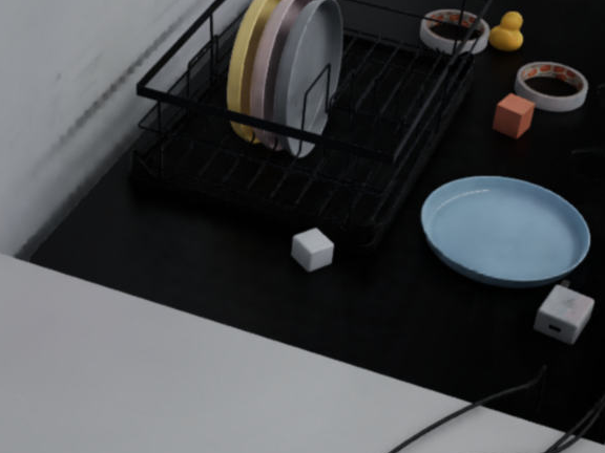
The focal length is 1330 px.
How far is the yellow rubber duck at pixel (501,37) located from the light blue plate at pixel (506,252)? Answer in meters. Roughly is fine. 0.4
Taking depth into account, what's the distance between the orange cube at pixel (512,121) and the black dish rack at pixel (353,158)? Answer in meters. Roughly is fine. 0.2
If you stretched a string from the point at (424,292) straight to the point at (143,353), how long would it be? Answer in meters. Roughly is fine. 0.4
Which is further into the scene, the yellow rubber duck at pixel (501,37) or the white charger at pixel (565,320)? yellow rubber duck
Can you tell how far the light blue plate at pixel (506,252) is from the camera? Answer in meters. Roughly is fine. 1.4
